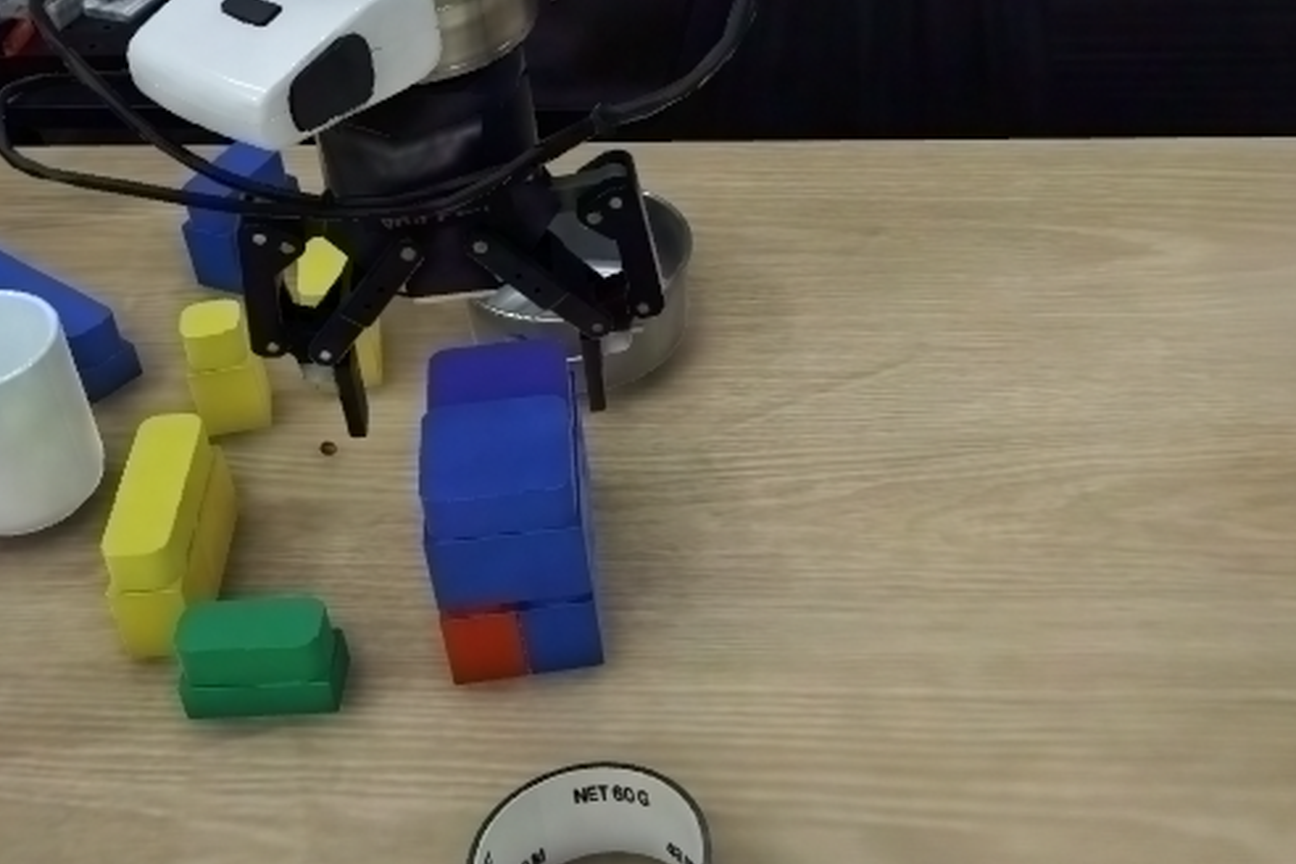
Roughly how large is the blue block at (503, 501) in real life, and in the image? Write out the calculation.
Actual size ≈ 8.3 cm
Endpoints: (492, 400), (514, 603)
Apparent size = √((514 - 492)² + (603 - 400)²) = 204 px
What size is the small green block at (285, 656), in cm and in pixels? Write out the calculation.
Actual size ≈ 6.8 cm
Endpoints: (179, 661), (350, 653)
Apparent size = √((350 - 179)² + (661 - 653)²) = 171 px
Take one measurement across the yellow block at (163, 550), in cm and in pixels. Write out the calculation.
Actual size ≈ 10.9 cm
Endpoints: (138, 658), (196, 416)
Apparent size = √((196 - 138)² + (658 - 416)²) = 249 px
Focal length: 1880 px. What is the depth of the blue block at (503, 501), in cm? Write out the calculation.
Distance = focal length · actual size / apparent size = 1880 · 8.3 / 204 = 76.5 cm
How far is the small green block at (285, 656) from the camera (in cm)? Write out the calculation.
Distance = focal length · actual size / apparent size = 1880 · 6.8 / 171 = 74.8 cm
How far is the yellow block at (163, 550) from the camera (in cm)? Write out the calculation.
Distance = focal length · actual size / apparent size = 1880 · 10.9 / 249 = 82.3 cm
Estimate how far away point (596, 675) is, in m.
0.790
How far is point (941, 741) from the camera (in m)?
0.756
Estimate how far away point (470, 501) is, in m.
0.727
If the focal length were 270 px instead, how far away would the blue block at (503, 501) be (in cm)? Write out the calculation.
Distance = focal length · actual size / apparent size = 270 · 8.3 / 204 = 11.0 cm
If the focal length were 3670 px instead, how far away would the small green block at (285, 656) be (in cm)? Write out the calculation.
Distance = focal length · actual size / apparent size = 3670 · 6.8 / 171 = 145.9 cm
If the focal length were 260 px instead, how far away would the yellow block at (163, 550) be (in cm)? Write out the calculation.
Distance = focal length · actual size / apparent size = 260 · 10.9 / 249 = 11.4 cm
